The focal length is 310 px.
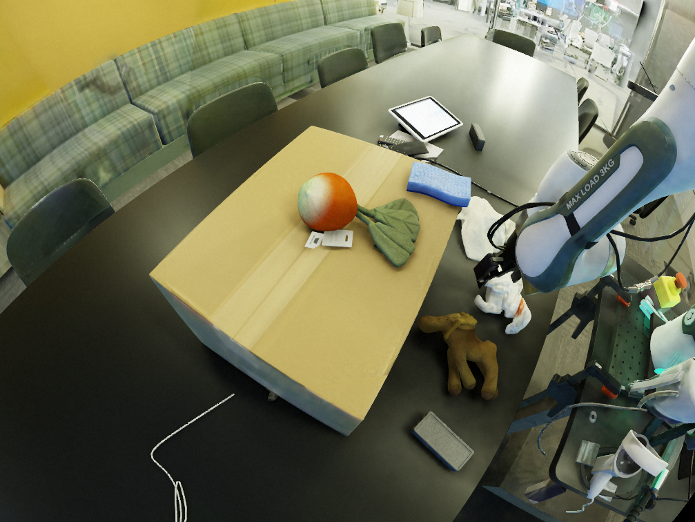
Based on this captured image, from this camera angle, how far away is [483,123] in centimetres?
122.0

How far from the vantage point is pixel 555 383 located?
492 millimetres

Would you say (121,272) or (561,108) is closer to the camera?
(121,272)

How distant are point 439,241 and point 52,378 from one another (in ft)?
3.020

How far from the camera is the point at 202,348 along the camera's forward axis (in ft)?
1.979

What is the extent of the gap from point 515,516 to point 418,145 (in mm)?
1590

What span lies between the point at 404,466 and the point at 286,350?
0.360 m

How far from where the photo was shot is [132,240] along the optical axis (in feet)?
2.473

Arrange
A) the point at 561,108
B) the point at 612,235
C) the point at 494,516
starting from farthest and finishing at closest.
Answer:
the point at 561,108 > the point at 494,516 > the point at 612,235

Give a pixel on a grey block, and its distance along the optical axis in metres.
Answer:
(431, 436), 0.504 metres

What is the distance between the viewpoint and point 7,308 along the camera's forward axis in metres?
0.557

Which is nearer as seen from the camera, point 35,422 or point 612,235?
point 612,235

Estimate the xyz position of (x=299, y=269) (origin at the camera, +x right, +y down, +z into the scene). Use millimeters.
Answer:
(-65, 12, 421)

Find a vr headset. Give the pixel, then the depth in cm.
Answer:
[639, 387], 31.9 cm

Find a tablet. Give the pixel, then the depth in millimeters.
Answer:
[424, 126], 1076 millimeters

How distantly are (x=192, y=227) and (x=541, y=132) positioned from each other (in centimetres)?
155.4

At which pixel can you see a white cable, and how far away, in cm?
(176, 518), 38.4 cm

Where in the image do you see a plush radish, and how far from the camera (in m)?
(321, 212), 0.423 m

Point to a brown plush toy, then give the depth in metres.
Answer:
[461, 334], 0.591 metres

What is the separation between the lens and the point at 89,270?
2.235 ft

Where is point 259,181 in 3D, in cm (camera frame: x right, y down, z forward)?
(-15.4, -14.0, 52.5)

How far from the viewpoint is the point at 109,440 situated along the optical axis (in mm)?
448

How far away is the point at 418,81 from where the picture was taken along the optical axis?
57.36 inches
